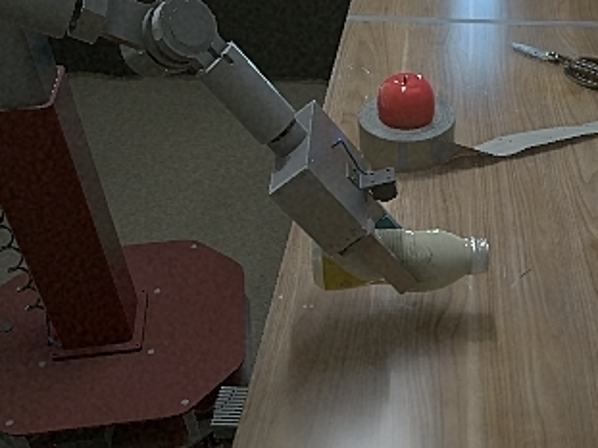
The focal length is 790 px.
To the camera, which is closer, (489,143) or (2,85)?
(489,143)

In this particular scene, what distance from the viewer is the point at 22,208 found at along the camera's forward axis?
4.554 ft

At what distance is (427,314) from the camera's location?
83.1cm

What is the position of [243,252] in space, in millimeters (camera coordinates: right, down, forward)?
(-155, 85, 2305)

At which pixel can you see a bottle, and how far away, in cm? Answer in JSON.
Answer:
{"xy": [433, 252], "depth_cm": 76.6}

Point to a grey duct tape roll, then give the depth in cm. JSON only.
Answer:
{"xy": [429, 149], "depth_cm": 102.1}

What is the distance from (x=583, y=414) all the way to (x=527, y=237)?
10.43 inches

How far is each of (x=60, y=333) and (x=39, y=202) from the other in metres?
0.309

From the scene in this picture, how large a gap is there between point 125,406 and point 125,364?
0.107 metres

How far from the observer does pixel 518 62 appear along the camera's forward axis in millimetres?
1255

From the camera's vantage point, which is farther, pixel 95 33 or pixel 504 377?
pixel 504 377

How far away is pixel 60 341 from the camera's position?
5.205 ft

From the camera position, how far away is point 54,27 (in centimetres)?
66.5

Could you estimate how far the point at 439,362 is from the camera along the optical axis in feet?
2.547

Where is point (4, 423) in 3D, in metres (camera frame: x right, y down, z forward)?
(-0.527, 0.364, 1.480)

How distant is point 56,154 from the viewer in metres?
1.328

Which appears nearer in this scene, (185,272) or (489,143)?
(489,143)

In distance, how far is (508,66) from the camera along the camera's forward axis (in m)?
1.248

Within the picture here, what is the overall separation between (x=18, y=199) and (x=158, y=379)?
41.5 centimetres
